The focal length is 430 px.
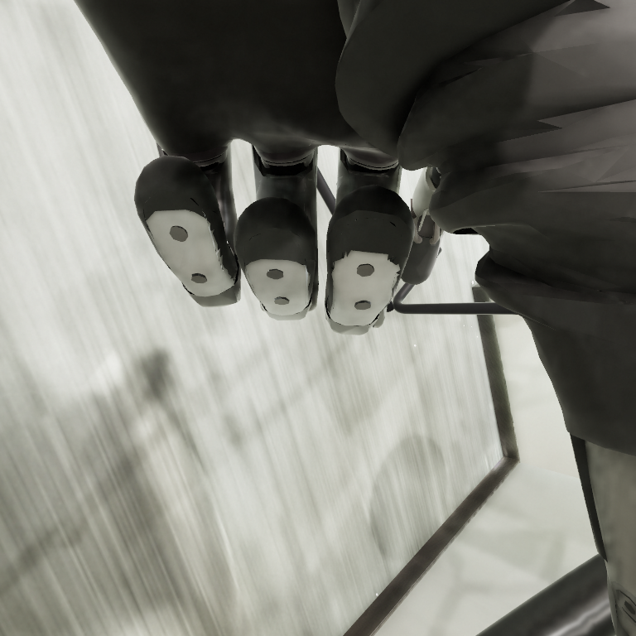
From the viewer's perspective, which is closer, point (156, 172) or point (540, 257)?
point (540, 257)

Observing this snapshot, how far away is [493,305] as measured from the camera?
698mm

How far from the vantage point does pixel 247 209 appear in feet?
0.201

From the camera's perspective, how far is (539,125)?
29 mm

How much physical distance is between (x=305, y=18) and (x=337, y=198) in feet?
0.163

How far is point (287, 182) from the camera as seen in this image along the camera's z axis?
93 mm

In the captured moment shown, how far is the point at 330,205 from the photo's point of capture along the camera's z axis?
77.3cm

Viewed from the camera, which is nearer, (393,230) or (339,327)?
(393,230)

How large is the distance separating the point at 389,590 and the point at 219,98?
110.7 centimetres

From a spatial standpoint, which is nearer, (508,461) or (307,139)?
(307,139)

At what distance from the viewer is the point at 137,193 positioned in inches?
2.39

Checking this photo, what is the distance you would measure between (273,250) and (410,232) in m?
0.020

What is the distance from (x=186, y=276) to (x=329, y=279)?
1.00 inches

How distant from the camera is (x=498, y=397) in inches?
48.45

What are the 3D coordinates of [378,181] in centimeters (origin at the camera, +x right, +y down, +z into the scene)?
(1.3, -2.9, 9.1)

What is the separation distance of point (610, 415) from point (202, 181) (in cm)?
5.6

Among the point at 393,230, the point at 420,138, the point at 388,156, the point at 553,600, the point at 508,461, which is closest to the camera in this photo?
the point at 420,138

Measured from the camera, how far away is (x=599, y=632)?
148mm

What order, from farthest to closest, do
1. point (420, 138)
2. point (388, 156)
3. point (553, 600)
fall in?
point (553, 600) > point (388, 156) > point (420, 138)

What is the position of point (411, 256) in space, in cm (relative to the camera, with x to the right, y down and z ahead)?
(3.0, -2.0, 14.0)

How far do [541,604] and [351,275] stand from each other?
0.536ft

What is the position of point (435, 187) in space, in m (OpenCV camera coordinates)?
(0.028, -0.031, 0.102)

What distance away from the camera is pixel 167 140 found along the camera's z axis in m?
0.075
